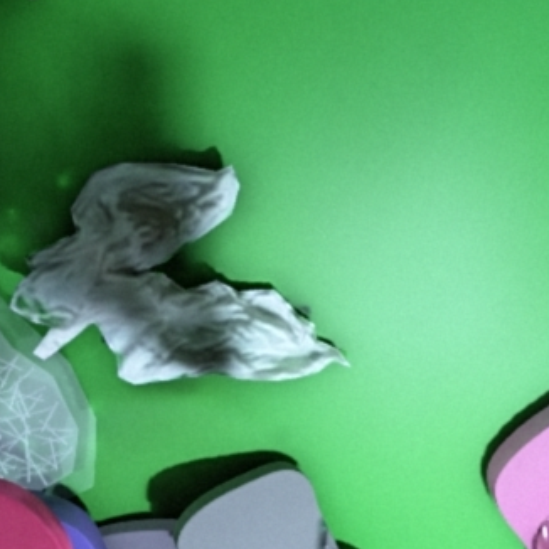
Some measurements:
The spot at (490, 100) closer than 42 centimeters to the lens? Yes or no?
yes
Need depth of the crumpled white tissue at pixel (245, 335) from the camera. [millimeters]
179 millimeters
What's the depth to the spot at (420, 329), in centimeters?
20.0 centimeters
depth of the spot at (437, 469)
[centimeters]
22.8 centimeters
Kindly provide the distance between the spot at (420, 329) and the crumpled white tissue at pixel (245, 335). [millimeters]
64 millimeters
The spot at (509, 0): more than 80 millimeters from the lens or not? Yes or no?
yes
